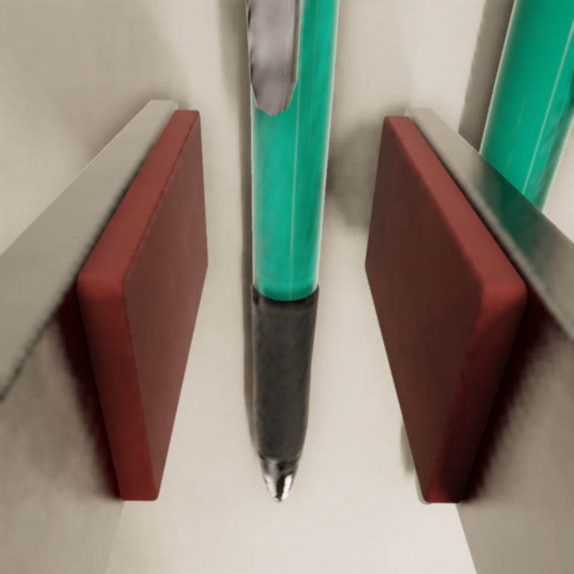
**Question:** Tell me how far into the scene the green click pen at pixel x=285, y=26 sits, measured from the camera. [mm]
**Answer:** 57 millimeters

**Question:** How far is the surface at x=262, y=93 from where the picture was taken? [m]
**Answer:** 0.062 meters

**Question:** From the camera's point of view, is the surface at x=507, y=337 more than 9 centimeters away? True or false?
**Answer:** False

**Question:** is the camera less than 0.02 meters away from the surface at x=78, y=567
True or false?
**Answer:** False

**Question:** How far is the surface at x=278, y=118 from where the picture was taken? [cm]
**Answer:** 6.7 centimeters

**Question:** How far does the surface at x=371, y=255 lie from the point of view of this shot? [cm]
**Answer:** 7.7 centimeters

